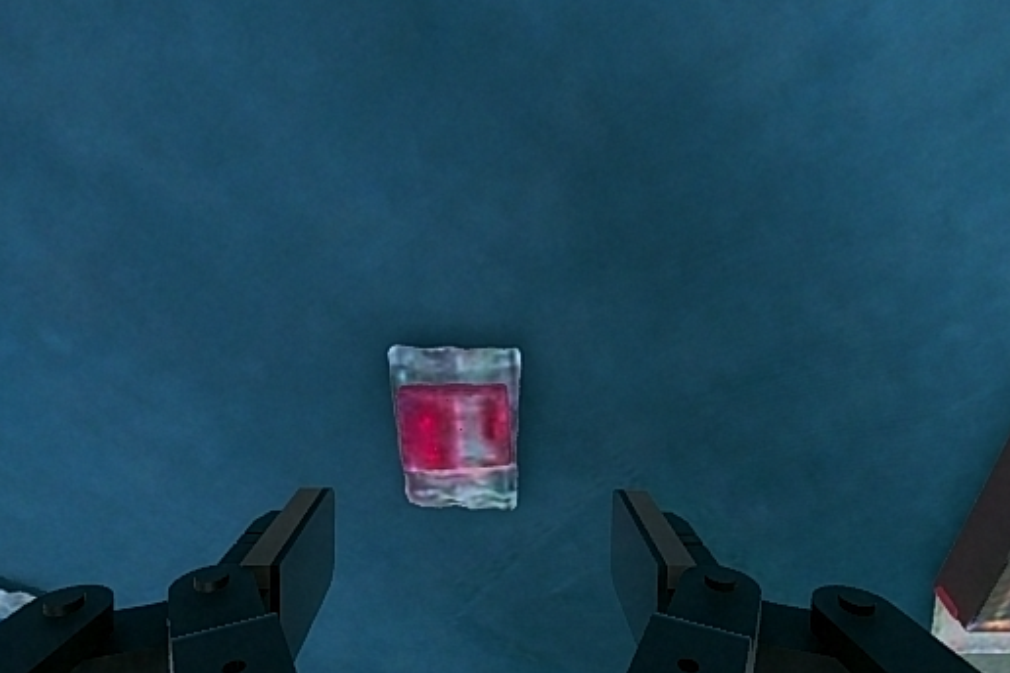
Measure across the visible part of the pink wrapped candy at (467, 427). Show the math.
Real size: about 4.1 cm
Opposite edges: (397, 425), (518, 429)
Apparent size = sqrt((518 - 397)^2 + (429 - 425)^2) = 121 px
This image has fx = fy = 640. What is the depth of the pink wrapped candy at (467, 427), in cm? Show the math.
Distance = focal length * real size / apparent size = 640 * 4.1 / 121 = 21.7 cm
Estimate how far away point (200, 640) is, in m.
0.08
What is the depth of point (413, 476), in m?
0.23
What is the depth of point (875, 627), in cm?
9.0
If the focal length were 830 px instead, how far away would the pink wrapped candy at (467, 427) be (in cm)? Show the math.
Distance = focal length * real size / apparent size = 830 * 4.1 / 121 = 28.1 cm
